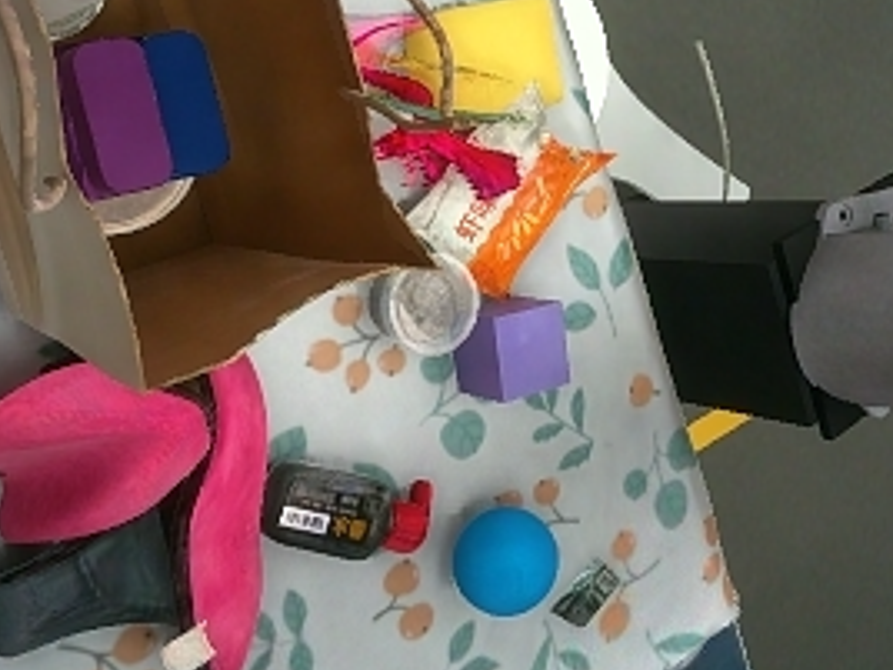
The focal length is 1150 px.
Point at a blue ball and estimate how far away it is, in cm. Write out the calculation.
Location: (524, 571)
Edges: (506, 506), (506, 616)
Apparent size = 616 - 506 = 110 px
Actual size ≈ 6.3 cm
Distance = focal length · actual size / apparent size = 1150 · 6.3 / 110 = 65.9 cm
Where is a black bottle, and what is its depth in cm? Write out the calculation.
Location: (314, 505)
Edges: (318, 553), (336, 470)
Apparent size = √((336 - 318)² + (553 - 470)²) = 85 px
Actual size ≈ 4.5 cm
Distance = focal length · actual size / apparent size = 1150 · 4.5 / 85 = 60.9 cm
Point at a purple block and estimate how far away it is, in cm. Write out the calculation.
Location: (498, 351)
Edges: (504, 300), (515, 399)
Apparent size = √((515 - 504)² + (399 - 300)²) = 100 px
Actual size ≈ 6.1 cm
Distance = focal length · actual size / apparent size = 1150 · 6.1 / 100 = 70.2 cm
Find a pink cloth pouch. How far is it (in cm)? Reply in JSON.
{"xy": [111, 555], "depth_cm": 54.9}
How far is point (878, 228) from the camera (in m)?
0.901
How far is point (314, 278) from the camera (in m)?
0.406
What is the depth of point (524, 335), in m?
0.681
